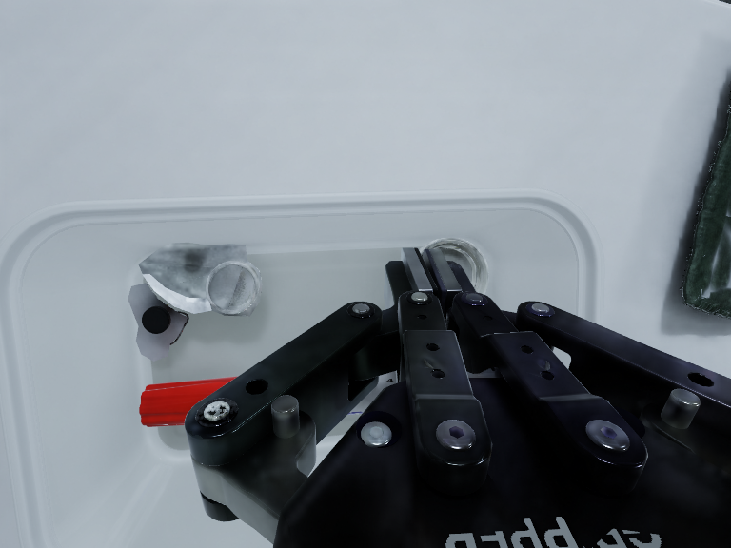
[request] Where along the depth axis is the spot at pixel x=385, y=285, counting from the camera?
1: 34 centimetres
2: 23 centimetres
3: 15 centimetres
[reply] 3
[request] Given the spot at pixel x=612, y=376 and the black disc @ x=154, y=320, return the one farther from the camera.
1: the spot at pixel x=612, y=376
2: the black disc @ x=154, y=320
[reply] 2
[request] Depth-wise, the grey packaging scrap @ x=174, y=265 or the spot at pixel x=698, y=397: which comes first?
1: the spot at pixel x=698, y=397
2: the grey packaging scrap @ x=174, y=265
[reply] 1
[request] depth from camera for the spot at pixel x=144, y=178
1: 16 centimetres
2: 10 centimetres
3: 6 centimetres
[reply] 1
[request] So how far away from us is the spot at pixel x=487, y=499 in this picture?
1: 4 centimetres
2: 7 centimetres
[reply] 2
[request] Looking at this photo, what's the depth of the spot at pixel x=701, y=283?
1: 12 centimetres
2: 18 centimetres
[reply] 2
